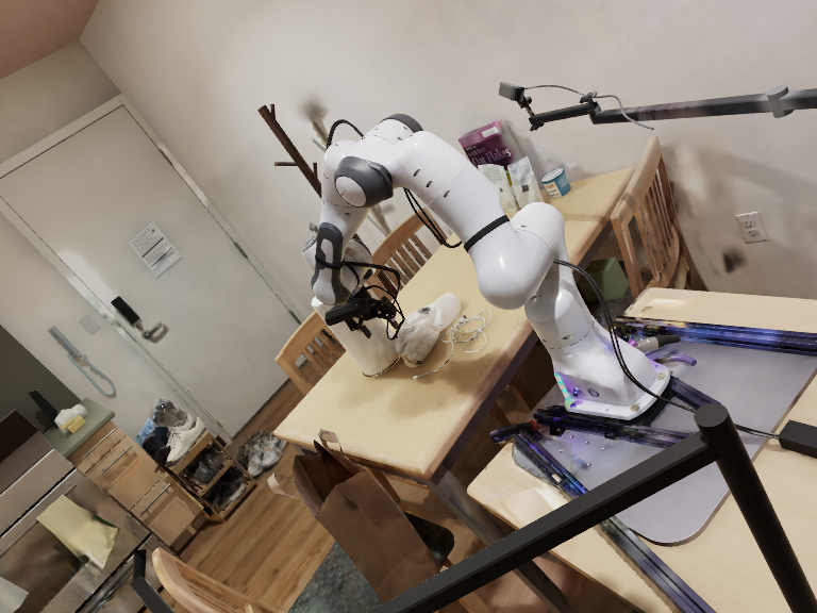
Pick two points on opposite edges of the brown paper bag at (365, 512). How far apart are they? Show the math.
Real size ~ 16.1 cm
Opposite edges: (336, 541), (388, 491)
Size in pixels = sqrt((388 - 336)**2 + (541 - 491)**2) = 72 px
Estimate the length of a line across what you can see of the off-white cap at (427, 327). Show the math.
Real size ~ 10.7 cm
Opposite edges: (410, 314), (438, 335)
Size in pixels = sqrt((438 - 410)**2 + (335 - 314)**2) = 35 px
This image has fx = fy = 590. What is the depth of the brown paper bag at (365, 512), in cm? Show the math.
Distance = focal length * real size / size in pixels = 590 * 16.1 / 72 = 131.9 cm
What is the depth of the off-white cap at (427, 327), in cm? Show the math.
Distance = focal length * real size / size in pixels = 590 * 10.7 / 35 = 180.4 cm
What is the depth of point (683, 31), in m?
1.65
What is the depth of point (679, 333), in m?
1.23
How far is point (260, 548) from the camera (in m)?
2.81
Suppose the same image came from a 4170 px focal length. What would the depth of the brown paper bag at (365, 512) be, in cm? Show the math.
Distance = focal length * real size / size in pixels = 4170 * 16.1 / 72 = 932.5 cm
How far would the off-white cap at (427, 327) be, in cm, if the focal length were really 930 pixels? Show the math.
Distance = focal length * real size / size in pixels = 930 * 10.7 / 35 = 284.3 cm
